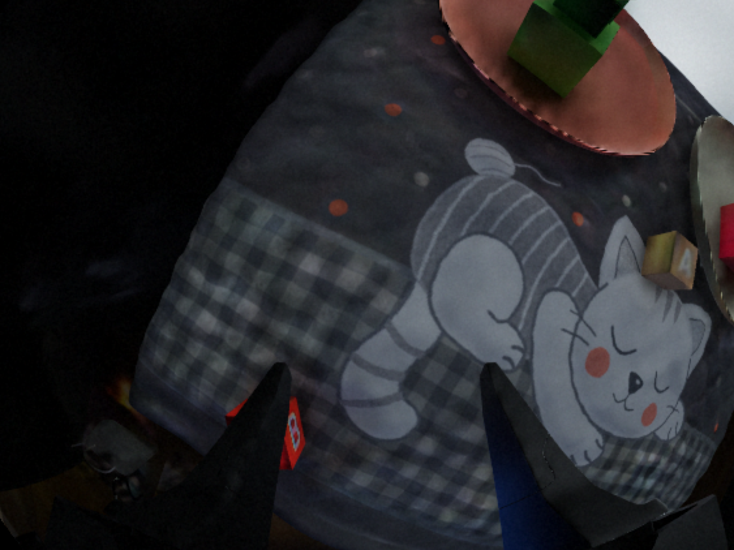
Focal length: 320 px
Prompt: The point at x=599, y=188 — depth? Roughly is fine. Say it as you would aloud.
Response: sixteen centimetres

Prompt: what depth is the small wooden block at pixel x=661, y=253 at
Roughly is fine. Say it as you would aloud.
Response: fourteen centimetres

Prompt: Estimate the camera's range to the point at x=296, y=149. Roughly is fine. Say it as you would aloud.
Response: seventeen centimetres

